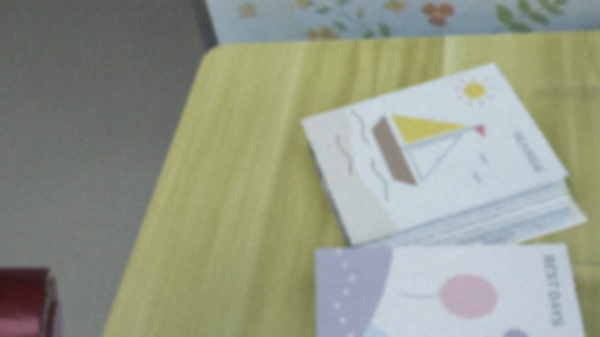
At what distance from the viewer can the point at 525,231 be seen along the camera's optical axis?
66.6 centimetres

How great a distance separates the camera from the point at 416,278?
23.91 inches

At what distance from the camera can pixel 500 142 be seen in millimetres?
692

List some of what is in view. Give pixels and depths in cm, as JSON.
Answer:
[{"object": "white photo album", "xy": [453, 333], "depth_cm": 58.1}]

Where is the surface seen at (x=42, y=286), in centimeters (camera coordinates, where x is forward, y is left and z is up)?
(20.8, 6.8, -3.1)

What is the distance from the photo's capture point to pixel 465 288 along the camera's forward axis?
598mm

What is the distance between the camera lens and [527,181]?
67.1 centimetres

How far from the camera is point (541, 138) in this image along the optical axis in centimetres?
69.1

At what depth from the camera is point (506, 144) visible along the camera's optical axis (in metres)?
0.691

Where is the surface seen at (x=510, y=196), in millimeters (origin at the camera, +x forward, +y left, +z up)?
(668, -160, -21)

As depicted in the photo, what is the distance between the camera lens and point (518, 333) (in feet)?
1.887
